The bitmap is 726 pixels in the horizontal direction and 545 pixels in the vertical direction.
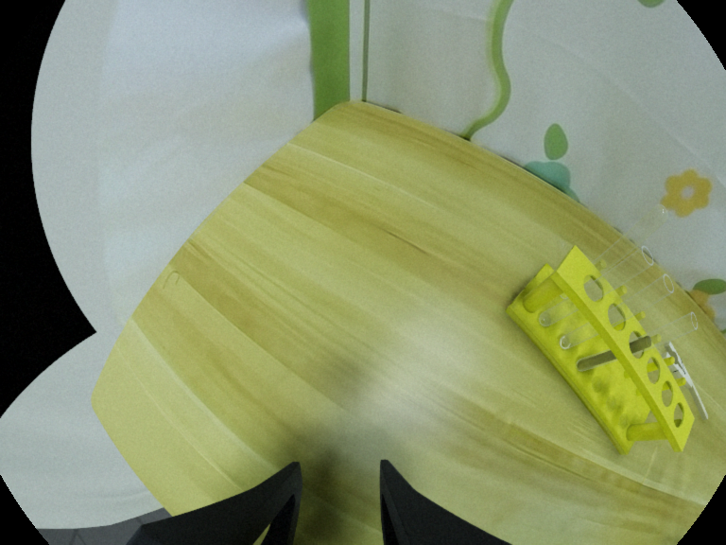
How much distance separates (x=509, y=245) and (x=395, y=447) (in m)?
0.237

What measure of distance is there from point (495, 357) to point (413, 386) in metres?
0.082

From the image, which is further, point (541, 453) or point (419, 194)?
point (419, 194)

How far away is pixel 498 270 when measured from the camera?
277mm

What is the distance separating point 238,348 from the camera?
244mm

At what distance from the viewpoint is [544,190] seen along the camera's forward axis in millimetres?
329

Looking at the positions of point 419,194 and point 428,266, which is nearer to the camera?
point 428,266

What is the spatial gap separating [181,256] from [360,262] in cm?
21.1

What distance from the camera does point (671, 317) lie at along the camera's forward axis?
240 mm

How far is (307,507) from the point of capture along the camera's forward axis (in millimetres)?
181

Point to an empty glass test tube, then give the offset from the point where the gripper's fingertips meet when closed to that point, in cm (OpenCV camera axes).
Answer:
(600, 262), offset (21.3, -9.1, 8.8)

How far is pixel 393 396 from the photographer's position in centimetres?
22.6

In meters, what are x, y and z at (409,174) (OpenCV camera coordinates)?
(0.058, -0.120, 0.335)

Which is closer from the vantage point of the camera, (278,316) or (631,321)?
(631,321)

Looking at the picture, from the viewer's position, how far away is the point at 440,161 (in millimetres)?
347

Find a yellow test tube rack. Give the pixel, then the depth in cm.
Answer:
(616,398), 19.6 cm

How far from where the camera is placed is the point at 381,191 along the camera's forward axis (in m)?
0.322

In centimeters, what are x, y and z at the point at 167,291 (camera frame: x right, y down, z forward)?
(-21.9, 2.2, 26.9)

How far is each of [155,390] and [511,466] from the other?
13.81 inches
